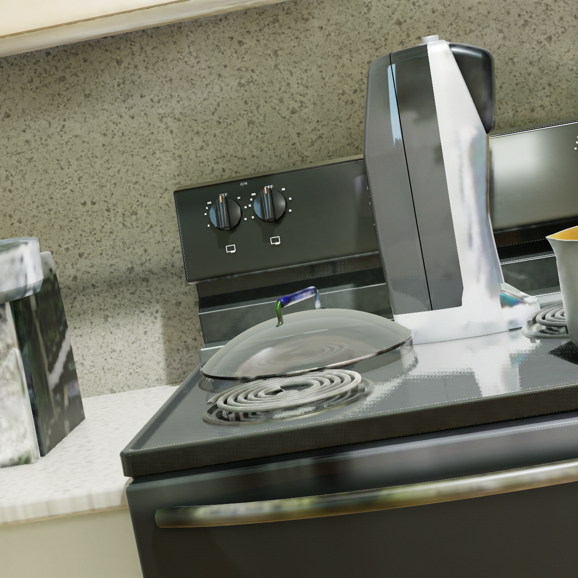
<question>What's the distance from my viewpoint to the glass lid seen at <348, 336>, in metres? Format: JSON</question>
<answer>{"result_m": 1.79}</answer>
<question>Is it the point at <157, 250> or the soda maker seen at <420, 231> that's closer to the camera? Format: JSON</question>
<answer>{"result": "soda maker seen at <420, 231>"}</answer>
<question>Give the depth of the point at <108, 6> relative to the camera. In metres, please. Format: JSON</question>
<answer>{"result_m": 1.83}</answer>
<question>Depth of the point at <58, 456> from the viewer, in metres? Format: JSON</question>
<answer>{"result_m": 1.84}</answer>
<question>Determine the distance from the soda maker seen at <420, 231> to the glass lid seen at <348, 336>. In metres, please. Format: JSON</question>
<answer>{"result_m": 0.19}</answer>
<question>Work out how far the point at <62, 387> is from the camera's viewpoint. In metres, please. Format: JSON</question>
<answer>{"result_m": 1.98}</answer>
